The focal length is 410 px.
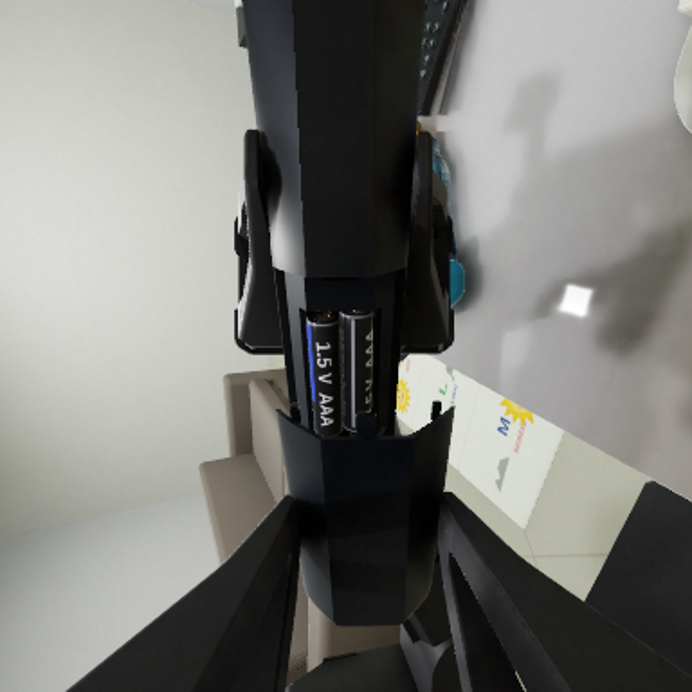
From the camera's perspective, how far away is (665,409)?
0.687ft

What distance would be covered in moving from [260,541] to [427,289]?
0.321ft

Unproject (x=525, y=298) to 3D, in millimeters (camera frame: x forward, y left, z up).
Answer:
(298, -131, 25)

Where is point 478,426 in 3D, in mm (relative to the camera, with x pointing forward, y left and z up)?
(1455, -503, -339)

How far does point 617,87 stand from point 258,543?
291mm

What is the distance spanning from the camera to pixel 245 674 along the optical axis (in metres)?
0.07

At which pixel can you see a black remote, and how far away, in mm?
(355, 78), 103 mm

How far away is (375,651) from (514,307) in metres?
0.37

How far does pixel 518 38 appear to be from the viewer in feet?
1.00

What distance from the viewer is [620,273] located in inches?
9.28

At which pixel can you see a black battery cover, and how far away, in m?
(375, 527), 0.087 m

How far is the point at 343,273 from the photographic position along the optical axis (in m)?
0.12

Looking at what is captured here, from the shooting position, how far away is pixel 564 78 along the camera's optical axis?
273 mm

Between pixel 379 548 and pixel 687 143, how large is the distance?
0.24m

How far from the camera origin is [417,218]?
0.387ft

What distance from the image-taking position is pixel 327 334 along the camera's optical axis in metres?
0.13
